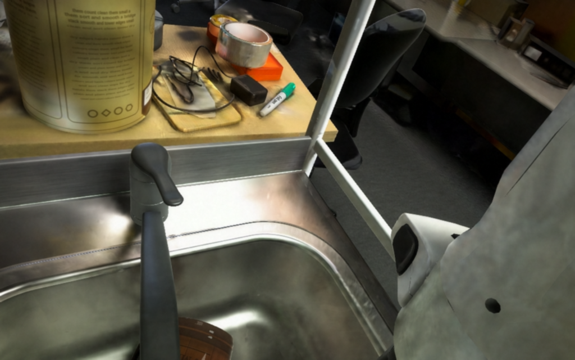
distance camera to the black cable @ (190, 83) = 69.4 cm
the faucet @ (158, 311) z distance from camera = 27.2 cm
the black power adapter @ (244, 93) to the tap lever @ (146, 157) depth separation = 29.8 cm
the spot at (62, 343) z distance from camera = 46.7 cm
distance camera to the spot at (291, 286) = 56.4 cm
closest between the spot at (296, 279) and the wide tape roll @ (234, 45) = The spot at (296, 279)
